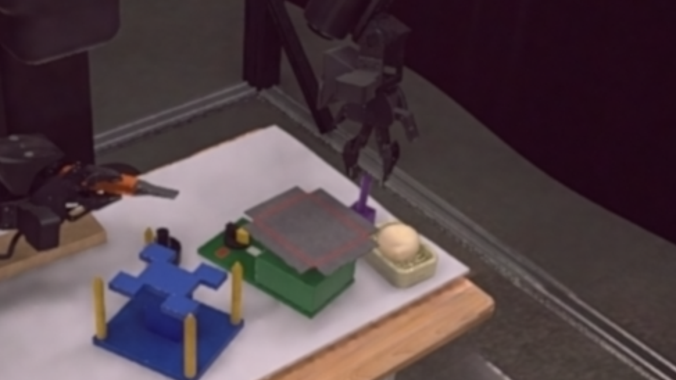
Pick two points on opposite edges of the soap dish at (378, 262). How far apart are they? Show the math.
Actual size: about 9.8 cm
Opposite edges: (377, 271), (438, 256)
Size in the image = sqrt((438 - 377)^2 + (271 - 256)^2) = 63 px
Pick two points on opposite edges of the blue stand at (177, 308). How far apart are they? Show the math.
Actual size: about 20.4 cm
Opposite edges: (112, 280), (237, 335)
Size in the image = sqrt((237 - 112)^2 + (335 - 280)^2) = 137 px
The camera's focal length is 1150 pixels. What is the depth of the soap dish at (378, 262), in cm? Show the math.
Depth = focal length * actual size / size in the image = 1150 * 9.8 / 63 = 178.9 cm
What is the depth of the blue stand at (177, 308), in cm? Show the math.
Depth = focal length * actual size / size in the image = 1150 * 20.4 / 137 = 171.2 cm
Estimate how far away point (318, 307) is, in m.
1.722
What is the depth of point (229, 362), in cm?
163.6
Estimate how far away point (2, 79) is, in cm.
194.9
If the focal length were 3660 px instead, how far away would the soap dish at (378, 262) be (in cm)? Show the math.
Depth = focal length * actual size / size in the image = 3660 * 9.8 / 63 = 569.3 cm
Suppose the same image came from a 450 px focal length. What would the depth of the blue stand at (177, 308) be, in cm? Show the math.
Depth = focal length * actual size / size in the image = 450 * 20.4 / 137 = 67.0 cm
